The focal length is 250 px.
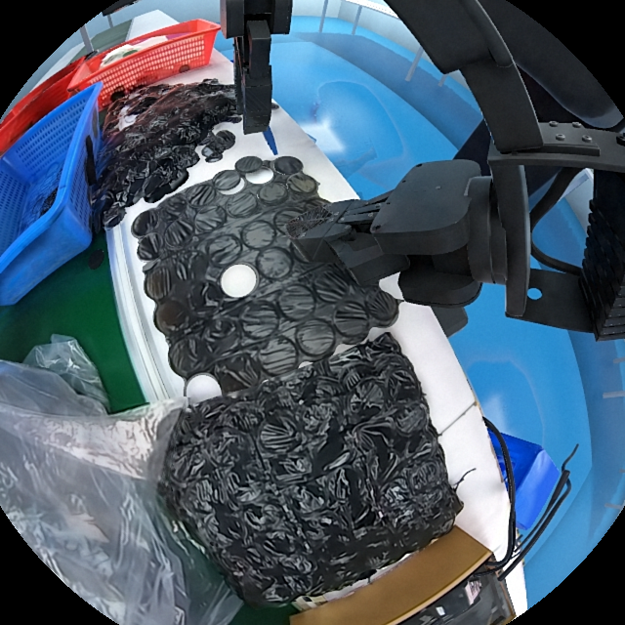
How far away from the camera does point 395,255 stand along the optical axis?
0.13 meters

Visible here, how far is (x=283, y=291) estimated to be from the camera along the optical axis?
0.26 m

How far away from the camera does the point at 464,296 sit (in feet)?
0.37

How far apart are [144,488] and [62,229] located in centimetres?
28.1

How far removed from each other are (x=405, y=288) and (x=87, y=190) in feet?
1.39

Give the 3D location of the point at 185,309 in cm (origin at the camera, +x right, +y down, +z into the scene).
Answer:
(-13.3, -0.4, 24.2)

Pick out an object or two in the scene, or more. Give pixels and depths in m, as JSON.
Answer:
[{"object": "dark grey disc", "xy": [147, 220], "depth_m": 0.261}, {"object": "blue basket", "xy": [75, 151], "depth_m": 0.160}, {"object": "dark grey sheet", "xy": [299, 309], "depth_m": 0.259}, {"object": "red basket", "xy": [171, 63], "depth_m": 0.323}]

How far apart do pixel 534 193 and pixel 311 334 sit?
405 millimetres

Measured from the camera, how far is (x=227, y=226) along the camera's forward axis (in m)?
0.27

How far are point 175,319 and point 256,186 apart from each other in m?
0.19

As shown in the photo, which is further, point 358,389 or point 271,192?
point 271,192

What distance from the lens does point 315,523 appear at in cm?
19.5

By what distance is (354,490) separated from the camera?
0.21 m

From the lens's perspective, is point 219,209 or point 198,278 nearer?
point 198,278

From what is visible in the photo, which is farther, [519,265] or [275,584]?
[275,584]

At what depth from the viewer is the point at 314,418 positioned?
22.6cm

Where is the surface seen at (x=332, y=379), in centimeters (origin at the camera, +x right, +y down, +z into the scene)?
(1.9, 6.4, 23.8)

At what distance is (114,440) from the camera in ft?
0.50
